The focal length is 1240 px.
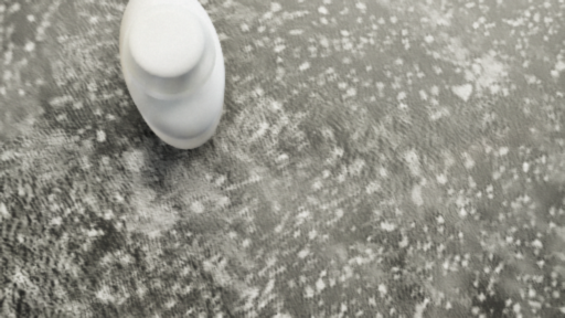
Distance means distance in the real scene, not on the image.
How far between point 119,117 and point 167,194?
0.085ft

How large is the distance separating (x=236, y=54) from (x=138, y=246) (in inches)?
2.42

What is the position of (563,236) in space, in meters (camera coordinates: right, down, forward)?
(0.081, 0.022, 0.358)

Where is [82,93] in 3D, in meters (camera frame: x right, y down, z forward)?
(-0.057, -0.019, 0.353)

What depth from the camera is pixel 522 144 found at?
359 mm

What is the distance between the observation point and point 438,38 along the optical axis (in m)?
0.36

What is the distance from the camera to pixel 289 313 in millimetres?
352

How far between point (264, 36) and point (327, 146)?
1.43 inches

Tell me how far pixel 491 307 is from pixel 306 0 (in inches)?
4.05

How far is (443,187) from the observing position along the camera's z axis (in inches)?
14.06

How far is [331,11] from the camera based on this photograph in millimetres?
359

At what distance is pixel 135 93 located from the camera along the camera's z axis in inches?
12.34

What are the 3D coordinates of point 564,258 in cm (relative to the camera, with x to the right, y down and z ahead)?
(8.1, 2.9, 35.8)

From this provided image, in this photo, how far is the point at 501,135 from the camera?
35.9 centimetres

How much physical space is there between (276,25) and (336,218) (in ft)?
0.19

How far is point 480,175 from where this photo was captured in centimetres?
35.8

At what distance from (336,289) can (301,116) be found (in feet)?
0.17

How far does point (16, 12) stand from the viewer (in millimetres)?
354
